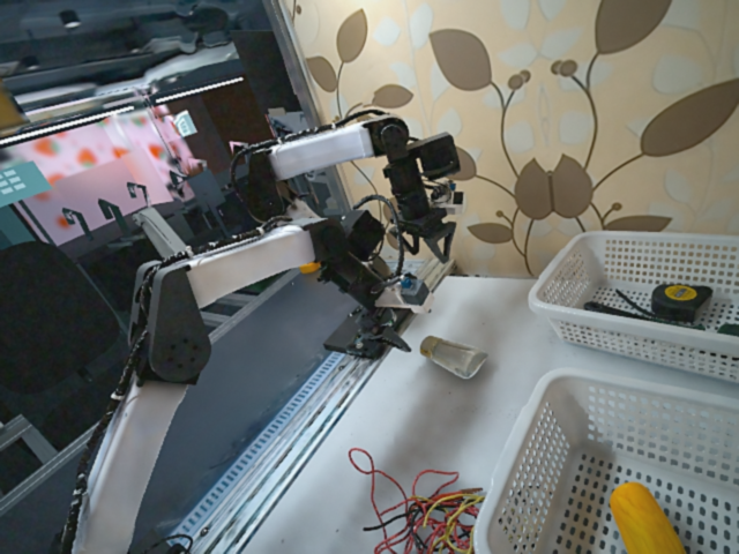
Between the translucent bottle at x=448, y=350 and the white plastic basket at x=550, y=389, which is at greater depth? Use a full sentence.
Checking the translucent bottle at x=448, y=350 against the white plastic basket at x=550, y=389, the farther from the camera turns out to be the translucent bottle.
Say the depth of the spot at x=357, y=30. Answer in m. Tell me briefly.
The spot at x=357, y=30 sits 0.845 m from the camera.
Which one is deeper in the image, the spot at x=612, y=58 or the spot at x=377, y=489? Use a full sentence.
Between the spot at x=612, y=58 and the spot at x=377, y=489, the one that lies farther from the camera is the spot at x=612, y=58.
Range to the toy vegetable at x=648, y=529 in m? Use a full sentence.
From where the picture was taken, the toy vegetable at x=648, y=529 is about 0.362 m away.
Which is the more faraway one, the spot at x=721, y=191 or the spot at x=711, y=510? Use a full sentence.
Out of the spot at x=721, y=191 and the spot at x=711, y=510, the one further from the camera is the spot at x=721, y=191.
